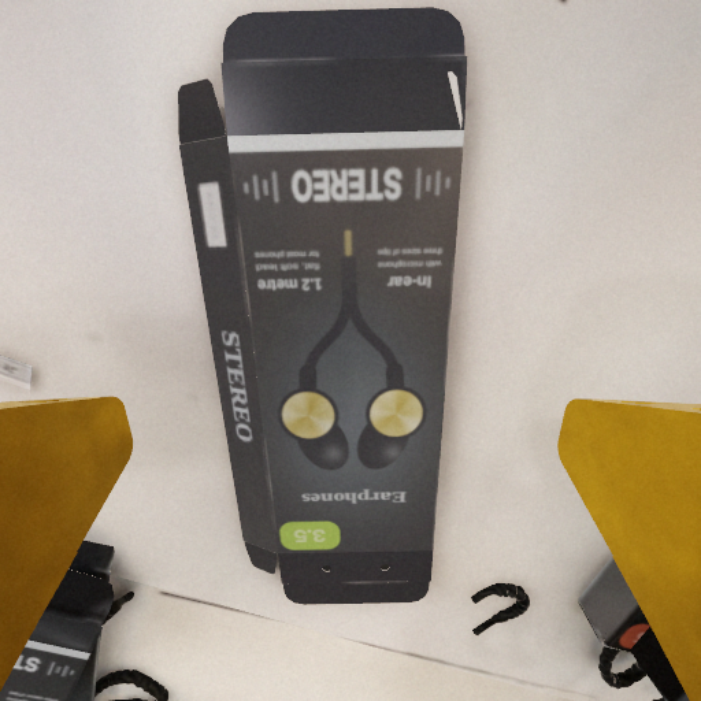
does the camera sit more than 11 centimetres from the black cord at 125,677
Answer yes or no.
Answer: Yes
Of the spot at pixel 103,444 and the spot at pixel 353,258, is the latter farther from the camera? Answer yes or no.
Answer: Yes
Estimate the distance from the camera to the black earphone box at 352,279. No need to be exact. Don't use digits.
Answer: Eleven centimetres
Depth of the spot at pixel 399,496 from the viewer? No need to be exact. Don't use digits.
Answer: Fourteen centimetres
